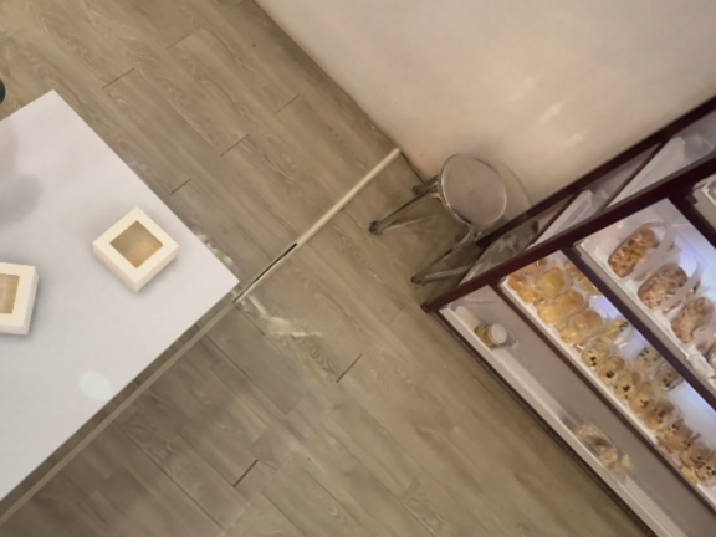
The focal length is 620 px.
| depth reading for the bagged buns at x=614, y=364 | 6.9 feet |
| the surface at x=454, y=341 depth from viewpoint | 8.3 feet |
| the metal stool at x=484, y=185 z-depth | 7.3 feet |
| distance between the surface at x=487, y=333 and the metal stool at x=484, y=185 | 2.0 feet |
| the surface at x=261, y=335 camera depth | 7.4 feet |
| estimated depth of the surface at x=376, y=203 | 8.5 feet |
